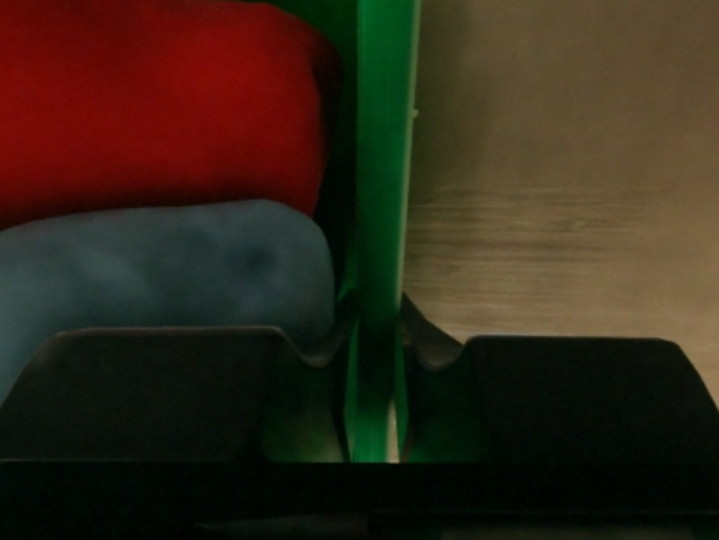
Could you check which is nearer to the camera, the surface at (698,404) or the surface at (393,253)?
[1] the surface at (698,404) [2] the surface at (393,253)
1
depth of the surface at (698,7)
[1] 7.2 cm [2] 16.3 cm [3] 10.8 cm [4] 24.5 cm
3
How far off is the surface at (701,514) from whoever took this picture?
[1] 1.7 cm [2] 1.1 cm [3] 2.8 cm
3
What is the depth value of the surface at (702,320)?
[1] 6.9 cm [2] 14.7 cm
2
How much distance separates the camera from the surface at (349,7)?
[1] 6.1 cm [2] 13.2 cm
2
